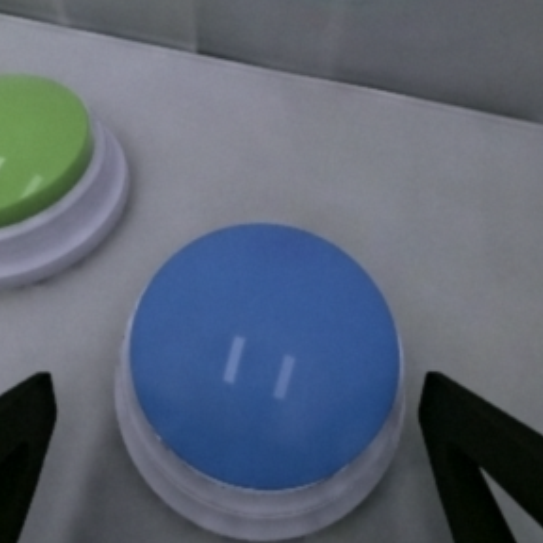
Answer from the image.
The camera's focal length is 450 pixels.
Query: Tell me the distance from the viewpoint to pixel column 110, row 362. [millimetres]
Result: 150 millimetres
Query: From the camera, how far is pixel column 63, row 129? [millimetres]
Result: 147 millimetres
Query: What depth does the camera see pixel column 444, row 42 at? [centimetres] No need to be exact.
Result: 21 centimetres
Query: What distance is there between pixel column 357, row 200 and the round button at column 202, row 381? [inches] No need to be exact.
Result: 4 inches
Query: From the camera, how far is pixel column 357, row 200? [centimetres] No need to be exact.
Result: 19 centimetres
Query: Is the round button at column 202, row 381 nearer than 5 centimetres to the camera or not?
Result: No
